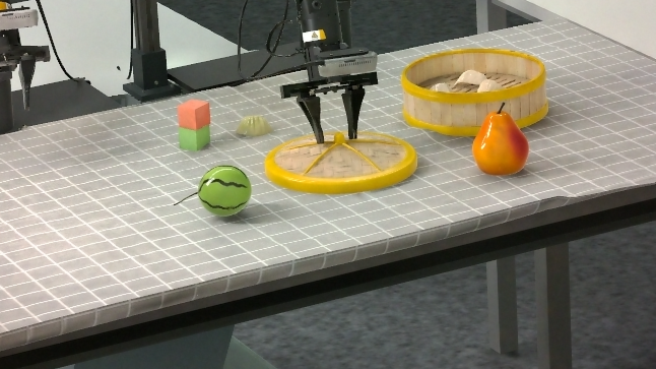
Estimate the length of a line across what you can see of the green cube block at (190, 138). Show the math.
True size ≈ 4.7 cm
Endpoints: (178, 140), (210, 137)
Size in pixels = √((210 − 178)² + (140 − 137)²) = 32 px
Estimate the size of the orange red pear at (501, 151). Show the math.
True size ≈ 8.4 cm
Endpoints: (483, 123), (514, 172)
Size in pixels = √((514 − 483)² + (172 − 123)²) = 58 px
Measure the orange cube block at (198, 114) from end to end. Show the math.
True size ≈ 4.9 cm
Endpoints: (177, 114), (210, 114)
Size in pixels = 210 − 177 = 33 px
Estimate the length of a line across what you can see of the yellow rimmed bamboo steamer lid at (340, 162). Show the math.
True size ≈ 22.3 cm
Endpoints: (265, 162), (417, 162)
Size in pixels = 417 − 265 = 152 px
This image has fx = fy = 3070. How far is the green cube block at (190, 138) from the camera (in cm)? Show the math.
Distance from the camera = focal length × true size / size in pixels = 3070 × 4.7 / 32 = 450.9 cm
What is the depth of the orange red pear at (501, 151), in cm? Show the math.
Distance from the camera = focal length × true size / size in pixels = 3070 × 8.4 / 58 = 444.6 cm
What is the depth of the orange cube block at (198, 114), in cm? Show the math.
Distance from the camera = focal length × true size / size in pixels = 3070 × 4.9 / 33 = 455.8 cm
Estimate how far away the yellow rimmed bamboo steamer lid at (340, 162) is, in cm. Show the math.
Distance from the camera = focal length × true size / size in pixels = 3070 × 22.3 / 152 = 450.4 cm
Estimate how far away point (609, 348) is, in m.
5.685
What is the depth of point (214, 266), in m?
4.171
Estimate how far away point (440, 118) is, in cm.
461.4
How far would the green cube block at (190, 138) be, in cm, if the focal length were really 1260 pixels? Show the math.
Distance from the camera = focal length × true size / size in pixels = 1260 × 4.7 / 32 = 185.1 cm
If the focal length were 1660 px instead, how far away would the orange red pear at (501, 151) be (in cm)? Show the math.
Distance from the camera = focal length × true size / size in pixels = 1660 × 8.4 / 58 = 240.4 cm
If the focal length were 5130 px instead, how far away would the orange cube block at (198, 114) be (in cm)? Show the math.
Distance from the camera = focal length × true size / size in pixels = 5130 × 4.9 / 33 = 761.7 cm
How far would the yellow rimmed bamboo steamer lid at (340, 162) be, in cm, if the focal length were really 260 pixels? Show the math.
Distance from the camera = focal length × true size / size in pixels = 260 × 22.3 / 152 = 38.1 cm
